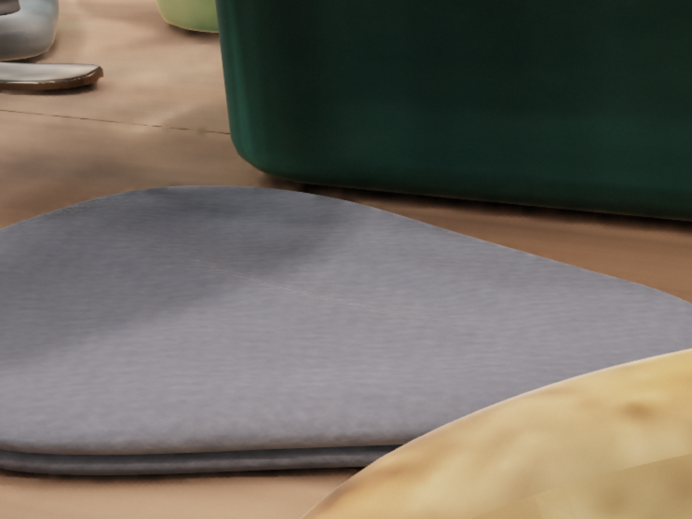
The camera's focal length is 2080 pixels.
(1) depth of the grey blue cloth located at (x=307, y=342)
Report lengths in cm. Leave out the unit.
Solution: 31.9
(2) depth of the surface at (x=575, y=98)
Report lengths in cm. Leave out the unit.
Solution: 38.9
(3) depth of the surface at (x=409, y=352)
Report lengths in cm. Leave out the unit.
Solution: 31.4
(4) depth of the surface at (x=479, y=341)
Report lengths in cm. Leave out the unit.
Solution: 31.7
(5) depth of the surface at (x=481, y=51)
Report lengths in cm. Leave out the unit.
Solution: 39.5
